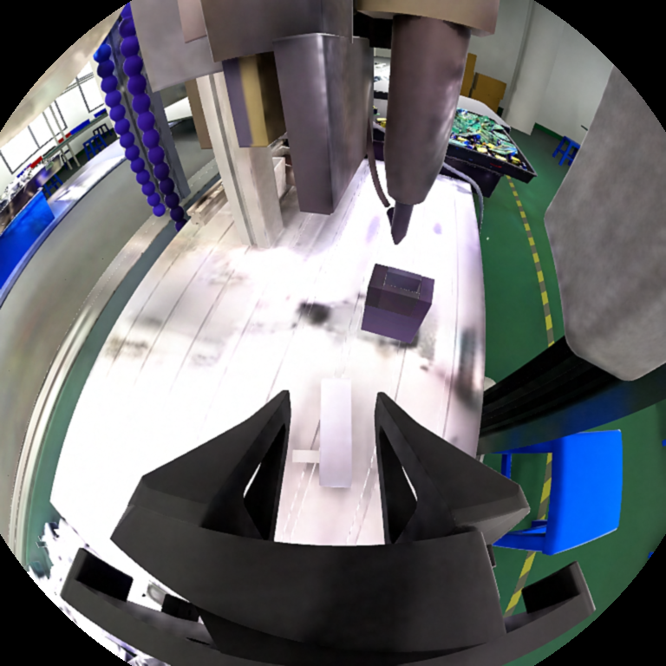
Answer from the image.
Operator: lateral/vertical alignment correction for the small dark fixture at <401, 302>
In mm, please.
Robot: right by 37 and up by 29
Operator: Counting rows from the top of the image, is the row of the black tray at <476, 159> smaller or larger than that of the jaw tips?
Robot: smaller
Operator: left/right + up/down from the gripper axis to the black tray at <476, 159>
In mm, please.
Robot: right by 197 and up by 168
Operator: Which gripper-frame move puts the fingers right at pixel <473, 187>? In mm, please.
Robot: right by 207, up by 128 and forward by 305
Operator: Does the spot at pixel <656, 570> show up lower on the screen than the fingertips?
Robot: yes
